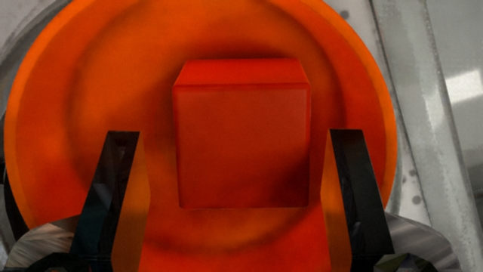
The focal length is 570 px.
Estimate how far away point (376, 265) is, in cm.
9.1
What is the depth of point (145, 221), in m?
0.130
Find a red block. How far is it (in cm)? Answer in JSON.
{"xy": [220, 149], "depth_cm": 12.5}
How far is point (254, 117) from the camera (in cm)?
12.2
